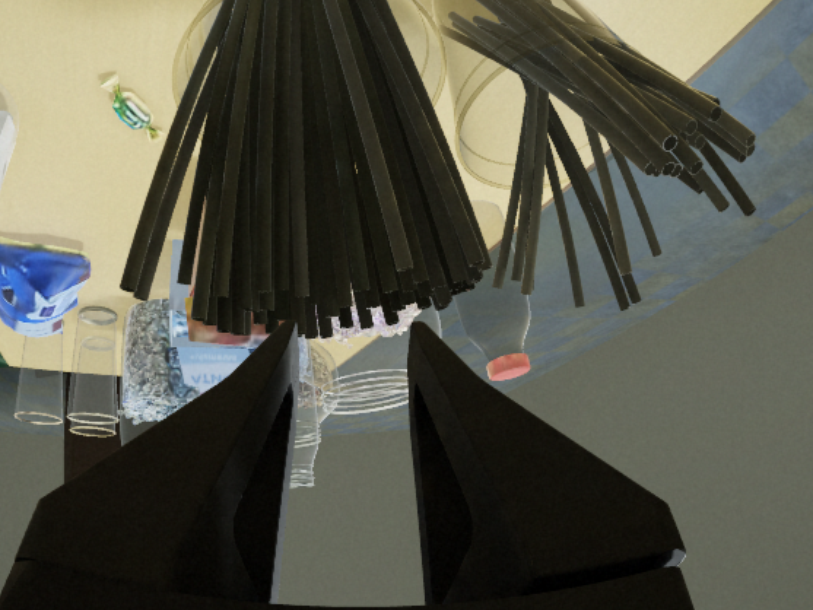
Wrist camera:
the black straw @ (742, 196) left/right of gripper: Right.
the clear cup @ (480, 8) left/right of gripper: Right.
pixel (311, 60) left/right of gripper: Left.
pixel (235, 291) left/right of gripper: Left.
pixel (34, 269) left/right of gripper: Left.
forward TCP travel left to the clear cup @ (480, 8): 6.3 in.
